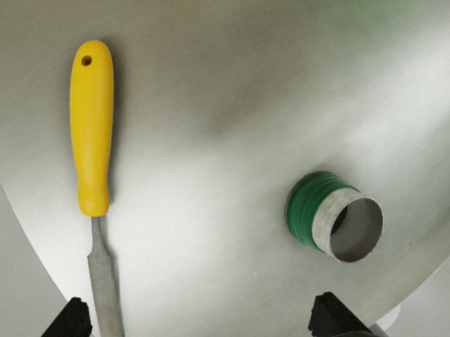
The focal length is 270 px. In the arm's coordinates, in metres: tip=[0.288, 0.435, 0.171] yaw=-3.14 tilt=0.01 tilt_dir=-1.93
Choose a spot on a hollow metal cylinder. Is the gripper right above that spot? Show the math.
Hollow metal cylinder: pixel (353, 238)
Spot straight below the gripper: (195, 229)
Offset right in the picture ≈ 0.108 m
Offset up in the picture ≈ -0.003 m
Picture right, in the arm's axes = (cos(yaw), sin(yaw)) = (cos(-3.14), sin(-3.14)) = (-1.000, -0.002)
Picture up, in the arm's axes = (-sin(yaw), cos(yaw)) = (0.002, -1.000)
Move = offset right × picture right + offset up × picture up = 0.108 × (-1.000, -0.002) + (-0.003) × (0.002, -1.000) = (-0.108, 0.003) m
Target = tip + move = (0.288, 0.435) + (-0.108, 0.003) = (0.180, 0.438) m
Distance to move = √((-0.108)² + 0.003²) = 0.108 m
Lined up (within 0.02 m)? 0.108 ≥ 0.02, so no
